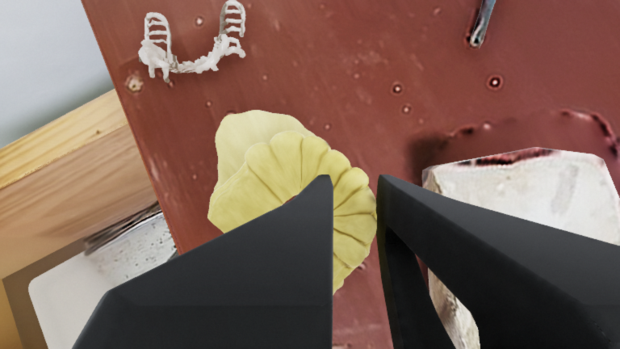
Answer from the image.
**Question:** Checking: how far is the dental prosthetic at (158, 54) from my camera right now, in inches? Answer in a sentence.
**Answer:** The range from the camera to the dental prosthetic at (158, 54) is 6.4 inches.

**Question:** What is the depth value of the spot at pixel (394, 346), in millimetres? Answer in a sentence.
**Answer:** The camera sees the spot at pixel (394, 346) at a depth of 90 millimetres.

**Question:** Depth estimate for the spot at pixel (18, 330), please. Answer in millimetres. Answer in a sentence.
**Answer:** The camera sees the spot at pixel (18, 330) at a depth of 353 millimetres.

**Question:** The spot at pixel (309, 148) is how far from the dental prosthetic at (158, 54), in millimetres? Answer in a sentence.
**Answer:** Measured point to point, the dental prosthetic at (158, 54) and the spot at pixel (309, 148) are 92 millimetres apart.

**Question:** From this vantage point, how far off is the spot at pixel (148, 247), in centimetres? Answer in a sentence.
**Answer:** The spot at pixel (148, 247) is at a depth of 34.3 centimetres.

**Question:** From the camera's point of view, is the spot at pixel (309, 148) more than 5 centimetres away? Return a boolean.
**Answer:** True

